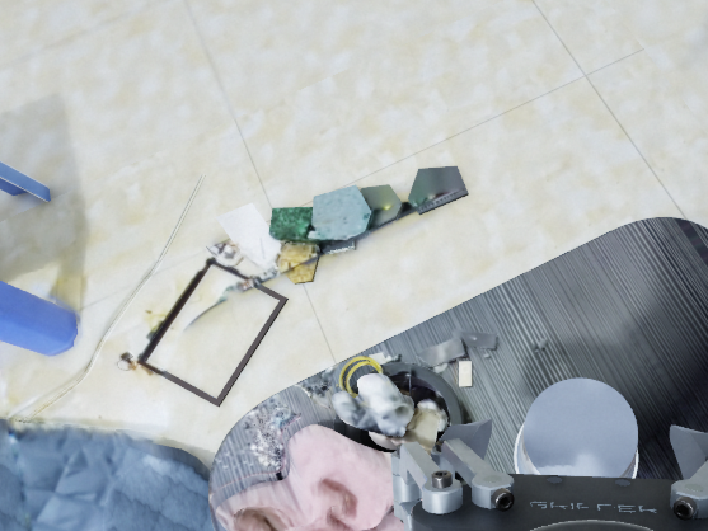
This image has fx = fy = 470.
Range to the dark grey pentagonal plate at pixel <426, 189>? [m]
Depth: 0.727 m.

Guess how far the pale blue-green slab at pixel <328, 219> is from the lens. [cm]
I'd estimate 75.2 cm.

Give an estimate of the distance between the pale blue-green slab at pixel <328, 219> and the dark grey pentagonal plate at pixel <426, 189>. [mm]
Around 141 mm.

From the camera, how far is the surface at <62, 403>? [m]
It's 0.776 m away.

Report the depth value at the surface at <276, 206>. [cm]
It's 81.3 cm away.

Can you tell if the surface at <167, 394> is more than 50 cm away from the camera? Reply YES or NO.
YES

